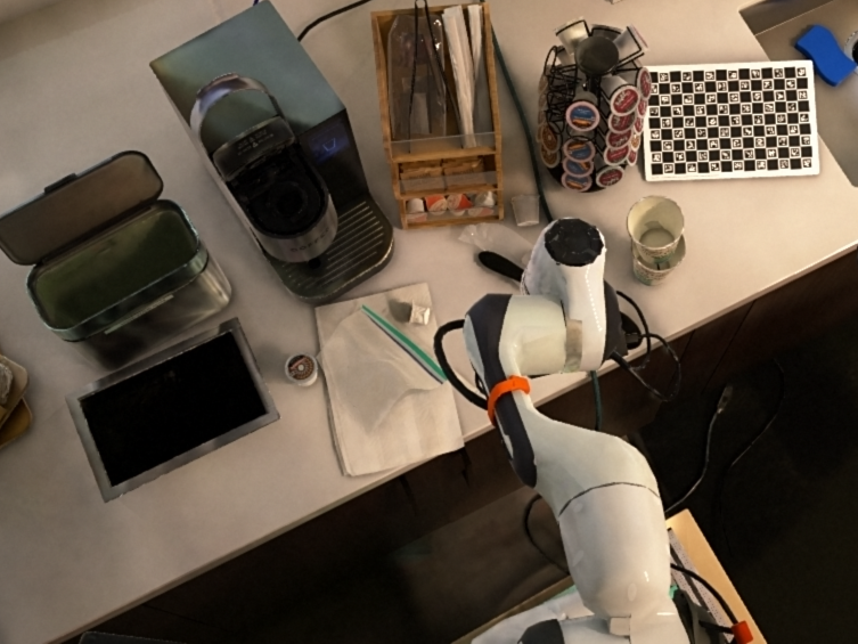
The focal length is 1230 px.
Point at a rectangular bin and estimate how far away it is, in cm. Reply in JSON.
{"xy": [122, 302], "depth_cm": 176.0}
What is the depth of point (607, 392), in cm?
221.2
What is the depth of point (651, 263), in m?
2.029
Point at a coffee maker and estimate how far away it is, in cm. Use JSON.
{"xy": [260, 65], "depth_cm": 179.2}
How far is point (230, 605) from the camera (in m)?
2.264
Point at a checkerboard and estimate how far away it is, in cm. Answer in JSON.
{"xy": [751, 105], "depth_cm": 211.3}
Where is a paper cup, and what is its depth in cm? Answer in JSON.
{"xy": [651, 210], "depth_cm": 191.7}
